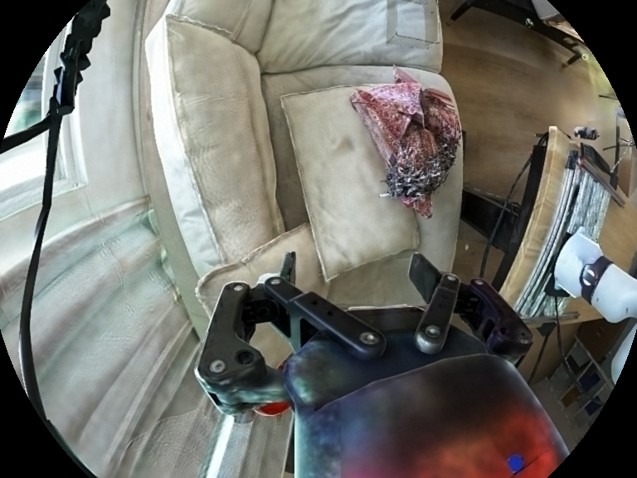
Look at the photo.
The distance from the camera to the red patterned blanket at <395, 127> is 449 mm.
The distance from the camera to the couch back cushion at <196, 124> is 372 mm.
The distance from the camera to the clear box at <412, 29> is 417 mm.
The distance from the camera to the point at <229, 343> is 72 mm.
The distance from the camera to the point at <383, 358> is 69 mm.
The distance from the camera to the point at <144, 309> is 486 mm.
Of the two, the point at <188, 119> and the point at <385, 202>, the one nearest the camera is the point at <188, 119>.
